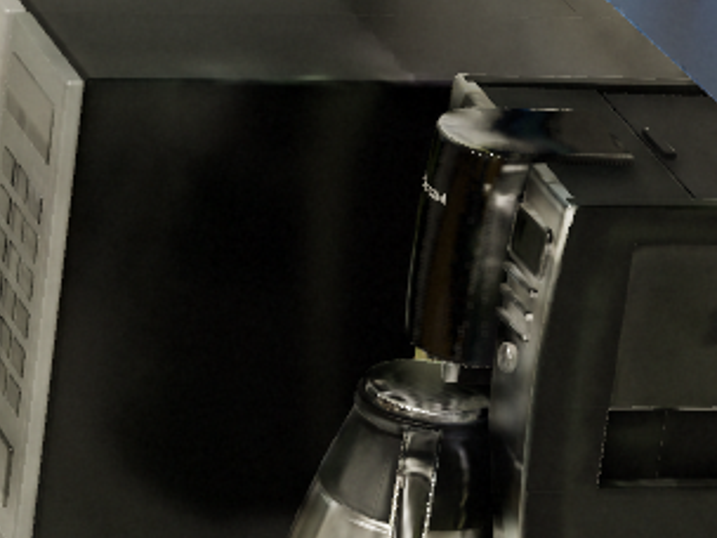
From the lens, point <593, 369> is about 3.0 m away.
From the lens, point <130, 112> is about 3.2 m away.
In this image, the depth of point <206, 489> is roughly 3.3 m.
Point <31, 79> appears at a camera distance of 3.2 m.
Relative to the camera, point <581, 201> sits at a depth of 3.0 m.
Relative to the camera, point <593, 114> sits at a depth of 3.1 m.
